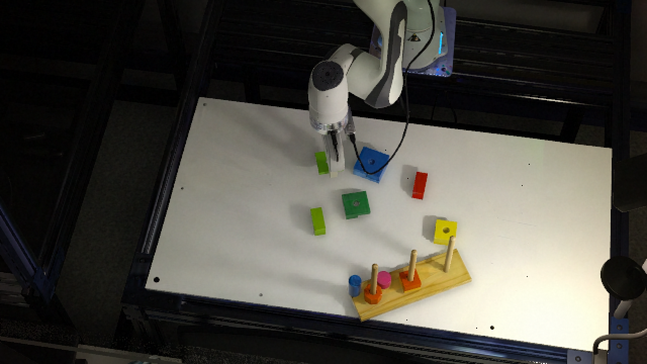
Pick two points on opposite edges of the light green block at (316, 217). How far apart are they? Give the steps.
True size: about 6.5 cm
Opposite edges: (315, 208), (320, 234)
Size in the image = sqrt((320 - 315)^2 + (234 - 208)^2) = 26 px
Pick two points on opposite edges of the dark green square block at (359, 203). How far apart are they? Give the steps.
True size: about 6.2 cm
Opposite edges: (343, 207), (368, 202)
Size in the image = sqrt((368 - 343)^2 + (207 - 202)^2) = 25 px
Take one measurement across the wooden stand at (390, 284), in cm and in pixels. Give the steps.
True size: about 27.9 cm
Opposite edges: (350, 299), (461, 258)
Size in the image = sqrt((461 - 350)^2 + (299 - 258)^2) = 118 px
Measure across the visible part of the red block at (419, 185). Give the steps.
True size: about 6.6 cm
Opposite edges: (417, 198), (422, 172)
Size in the image = sqrt((422 - 417)^2 + (198 - 172)^2) = 26 px
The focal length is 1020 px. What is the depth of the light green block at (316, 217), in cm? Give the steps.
Distance from the camera = focal length * true size / size in the image = 1020 * 6.5 / 26 = 255.0 cm
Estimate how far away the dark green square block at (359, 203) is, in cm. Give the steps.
Distance from the camera = focal length * true size / size in the image = 1020 * 6.2 / 25 = 253.0 cm
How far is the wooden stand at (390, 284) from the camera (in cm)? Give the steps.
Distance from the camera = focal length * true size / size in the image = 1020 * 27.9 / 118 = 241.2 cm
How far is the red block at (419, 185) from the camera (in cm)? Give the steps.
Distance from the camera = focal length * true size / size in the image = 1020 * 6.6 / 26 = 258.9 cm
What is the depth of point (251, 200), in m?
2.491
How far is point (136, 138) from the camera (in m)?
3.765
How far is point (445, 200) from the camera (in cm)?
248.4
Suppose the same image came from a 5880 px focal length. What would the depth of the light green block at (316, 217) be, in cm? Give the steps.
Distance from the camera = focal length * true size / size in the image = 5880 * 6.5 / 26 = 1470.0 cm
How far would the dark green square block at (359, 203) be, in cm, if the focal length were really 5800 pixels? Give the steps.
Distance from the camera = focal length * true size / size in the image = 5800 * 6.2 / 25 = 1438.4 cm
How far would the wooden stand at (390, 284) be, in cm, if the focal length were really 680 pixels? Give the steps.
Distance from the camera = focal length * true size / size in the image = 680 * 27.9 / 118 = 160.8 cm
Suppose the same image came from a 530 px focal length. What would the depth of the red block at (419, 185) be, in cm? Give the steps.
Distance from the camera = focal length * true size / size in the image = 530 * 6.6 / 26 = 134.5 cm
